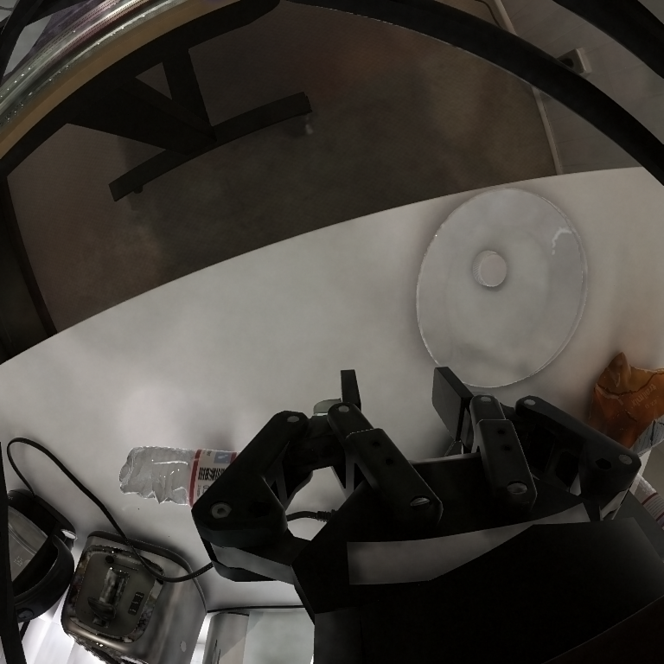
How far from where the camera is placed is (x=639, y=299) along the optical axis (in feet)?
0.906

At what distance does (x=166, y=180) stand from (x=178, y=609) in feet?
3.473

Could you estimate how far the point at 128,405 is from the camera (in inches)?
11.57

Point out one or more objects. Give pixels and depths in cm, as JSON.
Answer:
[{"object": "black power cord", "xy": [79, 484], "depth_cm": 33.1}, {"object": "plate", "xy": [532, 312], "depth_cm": 26.9}]

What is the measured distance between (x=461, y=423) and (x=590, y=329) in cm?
27.2

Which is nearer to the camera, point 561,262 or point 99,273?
point 561,262

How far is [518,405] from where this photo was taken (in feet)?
0.382

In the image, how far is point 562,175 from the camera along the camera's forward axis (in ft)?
0.764

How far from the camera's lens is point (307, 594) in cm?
5.6

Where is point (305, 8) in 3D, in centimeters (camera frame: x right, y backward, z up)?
(-8.2, -70.2, 100.7)

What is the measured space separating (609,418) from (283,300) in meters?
0.375

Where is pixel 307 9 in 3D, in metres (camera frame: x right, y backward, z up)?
(-0.076, -0.704, 1.000)

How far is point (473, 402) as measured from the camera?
0.122 m

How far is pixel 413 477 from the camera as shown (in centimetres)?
7.7

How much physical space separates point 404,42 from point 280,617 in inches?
57.83

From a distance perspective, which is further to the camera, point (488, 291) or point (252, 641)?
point (252, 641)

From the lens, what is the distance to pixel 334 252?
254mm

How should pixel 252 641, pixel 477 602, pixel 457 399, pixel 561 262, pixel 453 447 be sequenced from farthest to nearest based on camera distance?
pixel 252 641
pixel 453 447
pixel 561 262
pixel 457 399
pixel 477 602
